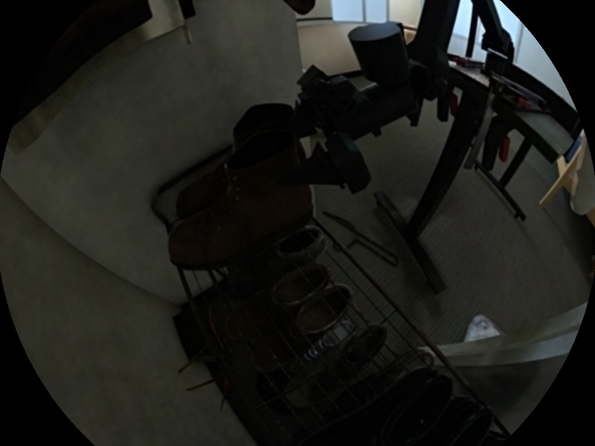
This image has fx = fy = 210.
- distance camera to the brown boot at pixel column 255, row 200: 28 cm
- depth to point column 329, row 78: 17 cm
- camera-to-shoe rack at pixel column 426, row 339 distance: 24 cm
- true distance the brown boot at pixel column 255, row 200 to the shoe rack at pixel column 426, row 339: 34 cm
